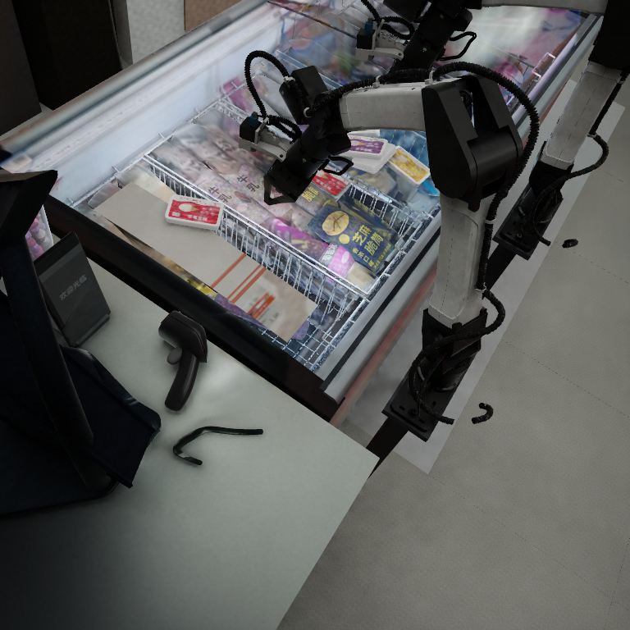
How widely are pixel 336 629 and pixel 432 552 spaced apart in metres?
0.34

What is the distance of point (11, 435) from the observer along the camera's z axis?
0.75 meters

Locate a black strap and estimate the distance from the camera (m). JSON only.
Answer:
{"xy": [176, 448], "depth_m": 0.787}

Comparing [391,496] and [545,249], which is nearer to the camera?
[391,496]

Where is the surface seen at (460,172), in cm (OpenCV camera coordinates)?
(16.2, -15.9, 63.3)

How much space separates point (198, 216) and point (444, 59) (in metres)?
0.52

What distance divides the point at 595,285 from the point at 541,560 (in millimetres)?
1125

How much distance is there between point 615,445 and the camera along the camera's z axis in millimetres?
1870

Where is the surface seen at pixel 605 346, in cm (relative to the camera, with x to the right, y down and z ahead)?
(106.8, 11.6, 208.8)

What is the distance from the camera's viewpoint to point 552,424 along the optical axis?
187.1cm

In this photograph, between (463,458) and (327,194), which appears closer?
(327,194)

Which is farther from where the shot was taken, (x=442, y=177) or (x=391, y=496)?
(x=391, y=496)

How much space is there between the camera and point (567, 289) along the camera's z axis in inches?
86.94

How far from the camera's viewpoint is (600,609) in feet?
5.17

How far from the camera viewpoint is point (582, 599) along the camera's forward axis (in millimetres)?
1584

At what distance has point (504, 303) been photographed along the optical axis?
6.937 feet

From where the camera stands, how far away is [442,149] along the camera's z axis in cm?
64.1

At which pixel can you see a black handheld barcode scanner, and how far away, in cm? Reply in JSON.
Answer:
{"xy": [193, 344], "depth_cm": 82.4}

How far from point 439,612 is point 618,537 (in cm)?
62.4
